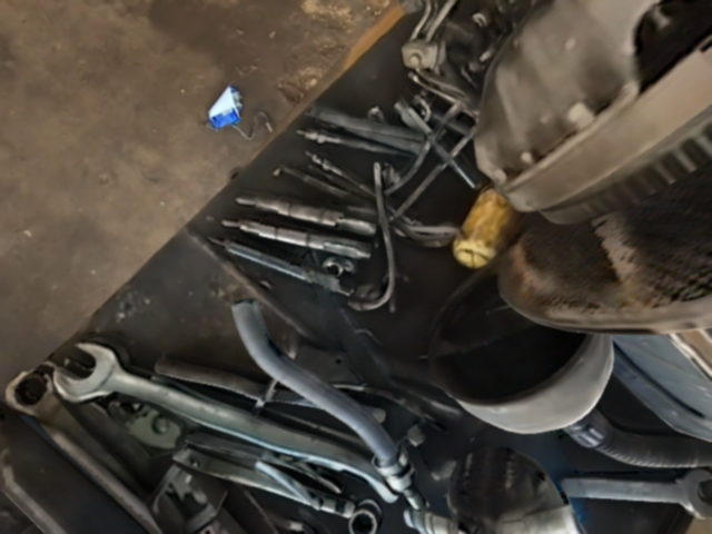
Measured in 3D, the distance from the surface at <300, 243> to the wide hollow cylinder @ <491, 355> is 0.21 metres.
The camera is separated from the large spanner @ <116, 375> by 0.29 metres.
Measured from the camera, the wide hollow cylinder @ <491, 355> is 0.33 metres away.
